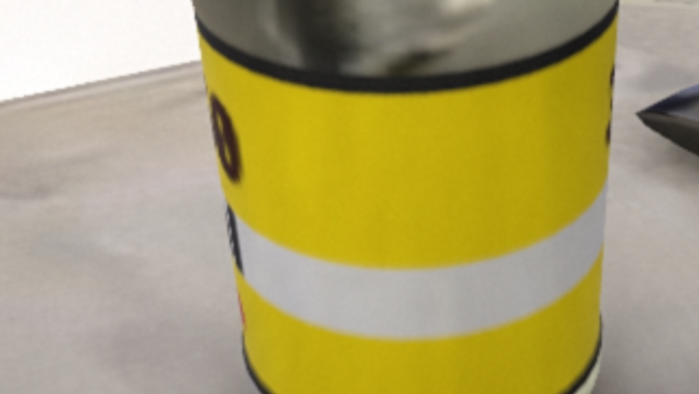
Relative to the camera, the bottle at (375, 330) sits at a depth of 20 centimetres.
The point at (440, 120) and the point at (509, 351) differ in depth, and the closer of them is the point at (440, 120).
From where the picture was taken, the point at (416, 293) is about 19 centimetres away.
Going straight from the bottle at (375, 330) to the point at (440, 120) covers 4 centimetres.
